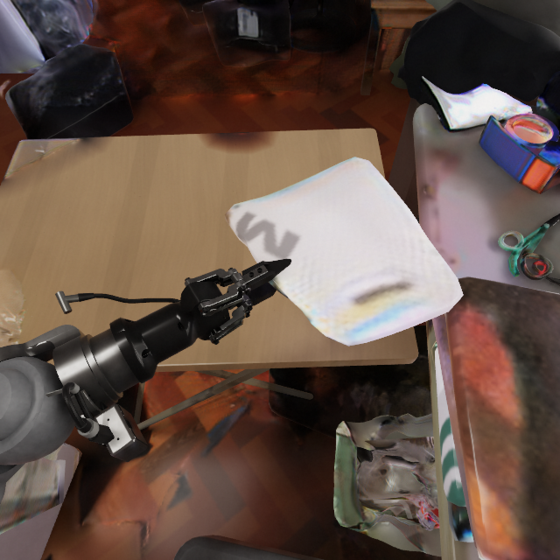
Of the white packet at (350, 284) and the green scissors at (532, 244), the one farther from the camera is the green scissors.
The actual distance between the white packet at (350, 284) and point (502, 498) is close to 24 cm.
The distance of the green scissors at (532, 244) from the green waste bin at (396, 428) is about 40 cm.
Of point (100, 351) and the green waste bin at (396, 428), the one sitting further away is the green waste bin at (396, 428).
